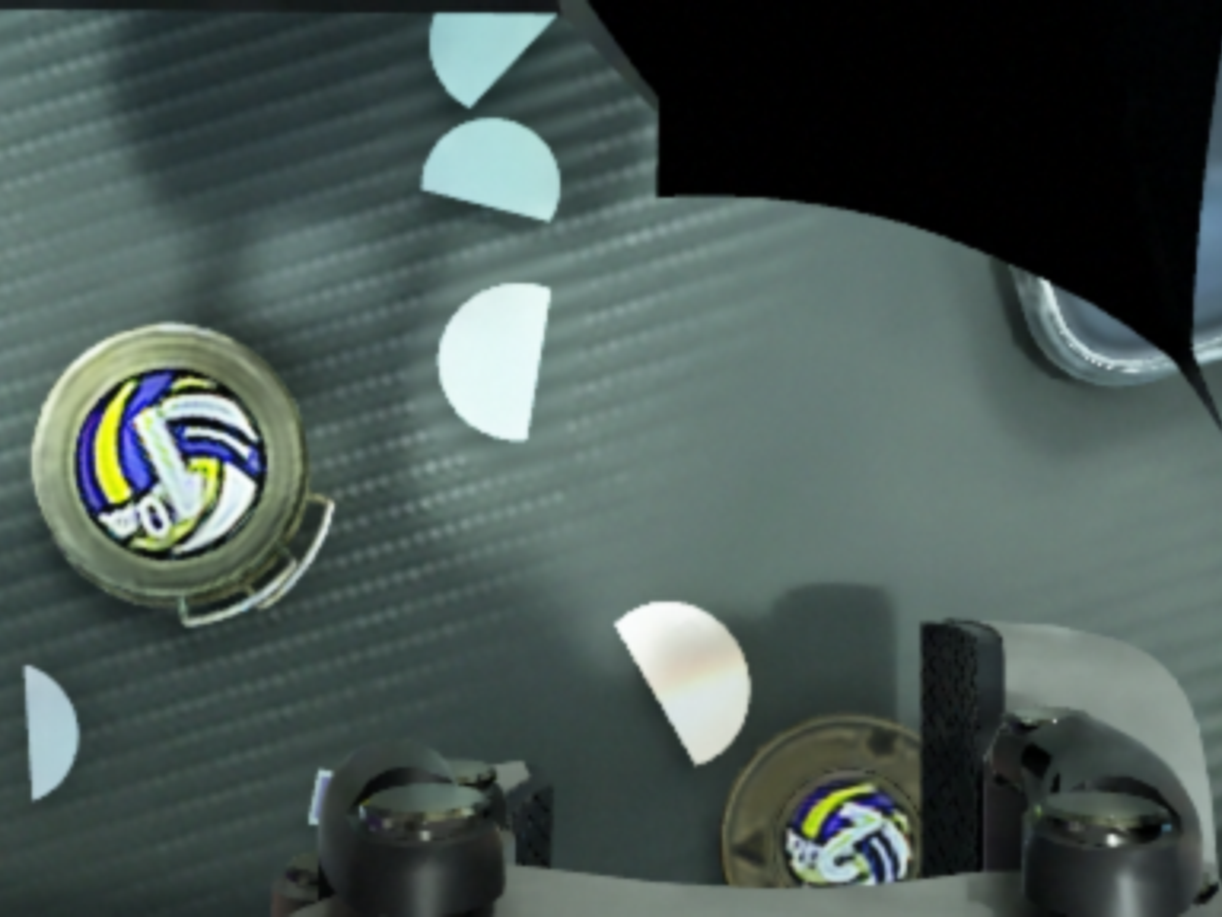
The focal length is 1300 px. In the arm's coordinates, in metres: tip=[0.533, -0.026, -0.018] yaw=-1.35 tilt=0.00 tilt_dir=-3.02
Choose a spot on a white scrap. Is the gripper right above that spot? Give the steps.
White scrap: pixel (698, 641)
Going straight down, the gripper lands at: (726, 775)
Error right in the picture ≈ -0.004 m
Error up in the picture ≈ 0.020 m
Picture right, in the arm's axes = (cos(yaw), sin(yaw)) = (cos(-1.35), sin(-1.35)) = (0.219, -0.976)
Picture up, in the arm's axes = (-sin(yaw), cos(yaw)) = (0.976, 0.219)
Move = error right * picture right + error up * picture up = -0.004 * (0.219, -0.976) + 0.020 * (0.976, 0.219) = (0.019, 0.008) m
Target = tip + move = (0.533, -0.026) + (0.019, 0.008) = (0.552, -0.018) m
Distance to move = sqrt(0.019^2 + 0.008^2) = 0.021 m
Lined up (within 0.02 m)? 0.021 >= 0.02, so no
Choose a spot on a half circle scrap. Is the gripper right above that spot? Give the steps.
Half circle scrap: pixel (501, 326)
Going straight down, the gripper lands at: (726, 775)
Error right in the picture ≈ -0.032 m
Error up in the picture ≈ 0.066 m
Picture right, in the arm's axes = (cos(yaw), sin(yaw)) = (cos(-1.35), sin(-1.35)) = (0.219, -0.976)
Picture up, in the arm's axes = (-sin(yaw), cos(yaw)) = (0.976, 0.219)
Move = error right * picture right + error up * picture up = -0.032 * (0.219, -0.976) + 0.066 * (0.976, 0.219) = (0.057, 0.046) m
Target = tip + move = (0.533, -0.026) + (0.057, 0.046) = (0.590, 0.020) m
Distance to move = sqrt(0.057^2 + 0.046^2) = 0.073 m
Lined up (within 0.02 m)? 0.073 >= 0.02, so no
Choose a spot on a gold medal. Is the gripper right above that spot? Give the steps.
Gold medal: pixel (147, 421)
Going straight down, the gripper lands at: (726, 775)
Error right in the picture ≈ -0.083 m
Error up in the picture ≈ 0.052 m
Picture right, in the arm's axes = (cos(yaw), sin(yaw)) = (cos(-1.35), sin(-1.35)) = (0.219, -0.976)
Picture up, in the arm's axes = (-sin(yaw), cos(yaw)) = (0.976, 0.219)
Move = error right * picture right + error up * picture up = -0.083 * (0.219, -0.976) + 0.052 * (0.976, 0.219) = (0.033, 0.092) m
Target = tip + move = (0.533, -0.026) + (0.033, 0.092) = (0.566, 0.066) m
Distance to move = sqrt(0.033^2 + 0.092^2) = 0.098 m
Lined up (within 0.02 m)? 0.098 >= 0.02, so no
